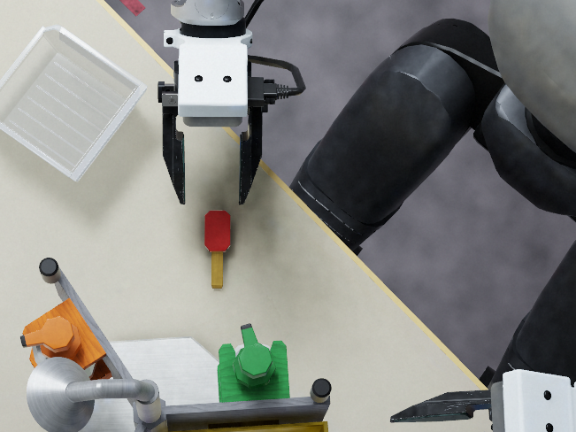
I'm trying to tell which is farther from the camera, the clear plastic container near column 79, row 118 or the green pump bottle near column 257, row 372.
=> The clear plastic container
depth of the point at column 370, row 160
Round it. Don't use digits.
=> Six feet
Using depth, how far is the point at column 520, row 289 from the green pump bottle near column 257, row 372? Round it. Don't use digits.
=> Four feet
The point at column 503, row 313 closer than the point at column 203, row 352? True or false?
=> False
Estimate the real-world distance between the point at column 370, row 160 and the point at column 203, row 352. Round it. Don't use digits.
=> One foot
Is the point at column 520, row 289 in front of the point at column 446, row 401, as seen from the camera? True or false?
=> False
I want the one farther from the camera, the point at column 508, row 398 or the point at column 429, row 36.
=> The point at column 429, row 36
